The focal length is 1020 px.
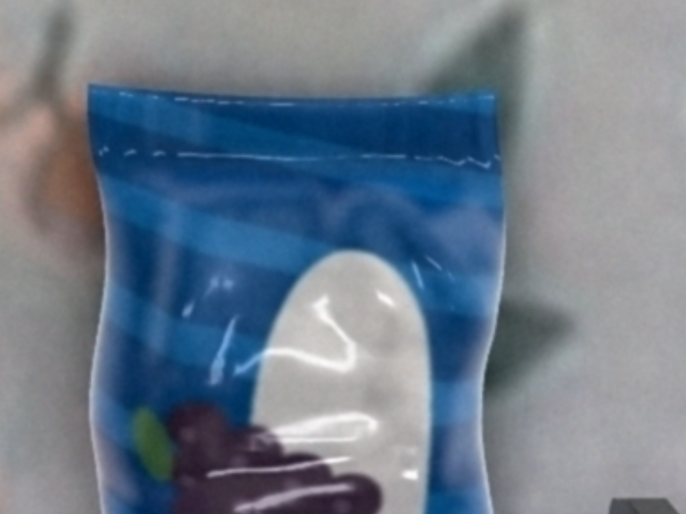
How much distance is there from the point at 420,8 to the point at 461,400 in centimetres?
6.2

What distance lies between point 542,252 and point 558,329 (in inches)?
0.49

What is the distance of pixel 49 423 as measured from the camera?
168mm

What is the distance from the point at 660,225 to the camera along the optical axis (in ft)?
0.527

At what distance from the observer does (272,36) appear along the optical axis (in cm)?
15.9

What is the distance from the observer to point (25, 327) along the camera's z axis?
166 mm

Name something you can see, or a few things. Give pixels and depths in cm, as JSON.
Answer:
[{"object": "blue small snack packet", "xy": [259, 445], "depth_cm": 13.2}]

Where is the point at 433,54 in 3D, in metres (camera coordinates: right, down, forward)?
(0.014, -0.032, 0.159)

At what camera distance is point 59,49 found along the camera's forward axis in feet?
0.527

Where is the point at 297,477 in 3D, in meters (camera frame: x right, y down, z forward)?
(-0.006, 0.027, 0.132)

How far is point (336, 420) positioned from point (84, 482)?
2.20 inches

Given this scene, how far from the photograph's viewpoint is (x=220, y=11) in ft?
0.522

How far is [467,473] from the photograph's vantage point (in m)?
0.141

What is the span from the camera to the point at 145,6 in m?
0.159
